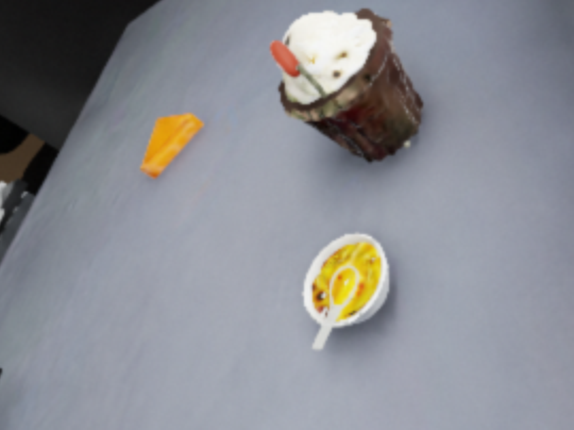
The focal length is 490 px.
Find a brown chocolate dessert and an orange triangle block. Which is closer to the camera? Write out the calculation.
Brown chocolate dessert: pixel (319, 86), depth ≈ 19.7 cm
Orange triangle block: pixel (181, 130), depth ≈ 38.9 cm
Depths: 19.7 < 38.9
Closer to the camera: brown chocolate dessert
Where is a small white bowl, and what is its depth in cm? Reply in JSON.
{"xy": [328, 286], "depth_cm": 20.1}
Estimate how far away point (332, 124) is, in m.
0.22
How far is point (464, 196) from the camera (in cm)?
20.2
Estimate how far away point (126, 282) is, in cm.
34.0
